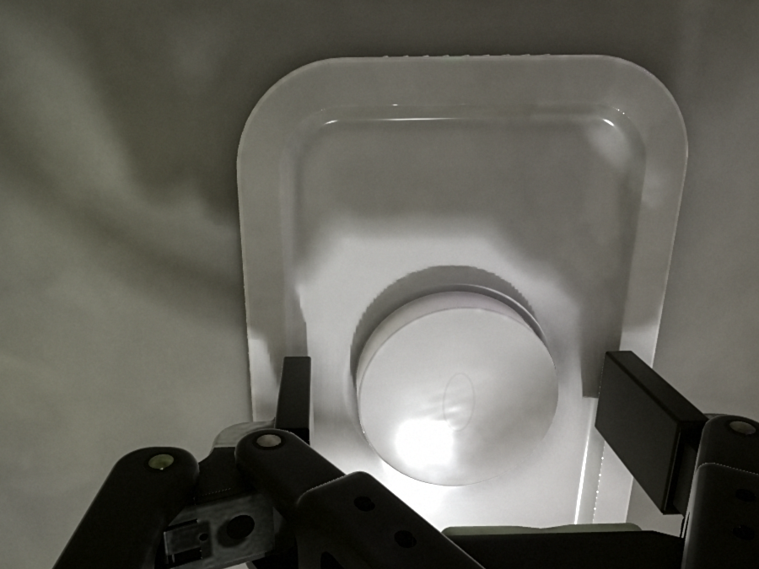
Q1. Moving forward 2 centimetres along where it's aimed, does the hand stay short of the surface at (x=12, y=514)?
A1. Yes.

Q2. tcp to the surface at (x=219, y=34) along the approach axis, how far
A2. The surface at (x=219, y=34): 3.2 centimetres.

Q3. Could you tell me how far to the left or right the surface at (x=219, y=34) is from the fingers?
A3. Approximately 6.1 centimetres to the left.

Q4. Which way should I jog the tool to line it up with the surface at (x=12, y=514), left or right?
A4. The surface at (x=12, y=514)? left.

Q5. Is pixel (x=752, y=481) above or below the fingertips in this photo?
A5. In the photo, pixel (x=752, y=481) is below the fingertips.

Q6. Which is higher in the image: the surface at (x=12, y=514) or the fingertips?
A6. In the image, the fingertips appear higher than the surface at (x=12, y=514).

